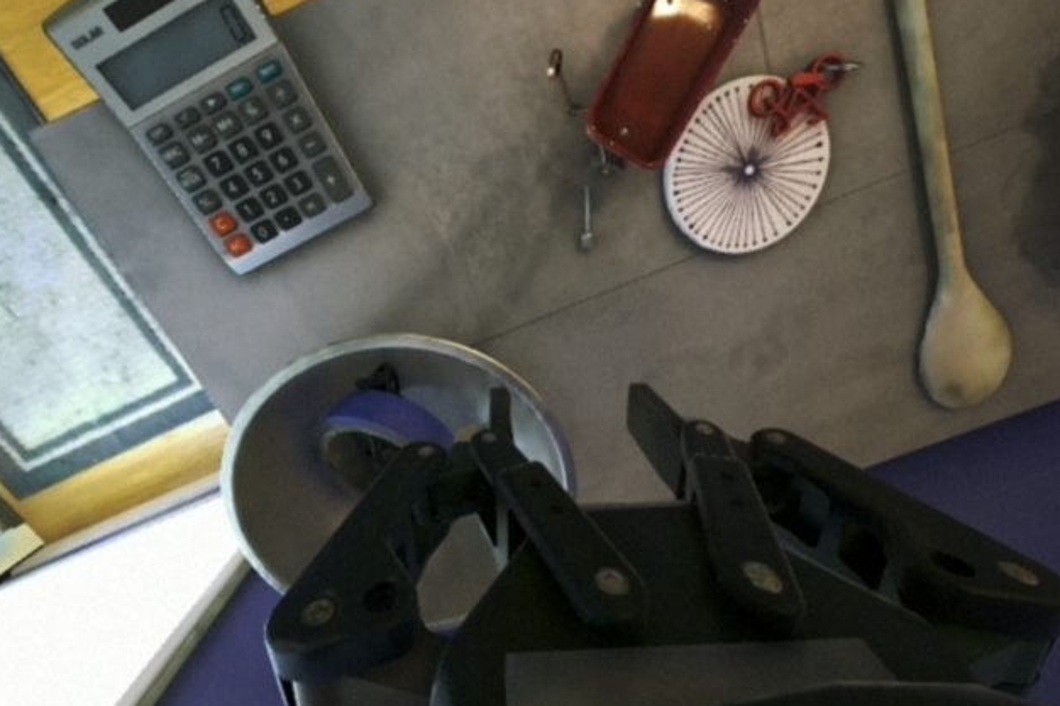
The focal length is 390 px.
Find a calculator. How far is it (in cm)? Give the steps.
Location: (236, 92)
Edges: (143, 149), (296, 58)
Apparent size = √((296 − 143)² + (149 − 58)²) = 178 px
Real size ≈ 10.1 cm
Depth = focal length × real size ÷ apparent size = 390 × 10.1 ÷ 178 = 22.1 cm
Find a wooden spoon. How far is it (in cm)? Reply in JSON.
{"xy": [969, 356], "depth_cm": 29.1}
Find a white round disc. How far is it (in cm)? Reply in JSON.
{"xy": [745, 210], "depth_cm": 25.1}
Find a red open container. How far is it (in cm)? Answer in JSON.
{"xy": [666, 68], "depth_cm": 21.0}
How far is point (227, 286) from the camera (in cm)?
25.6
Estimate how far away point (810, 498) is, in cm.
10.9
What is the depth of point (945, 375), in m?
0.295
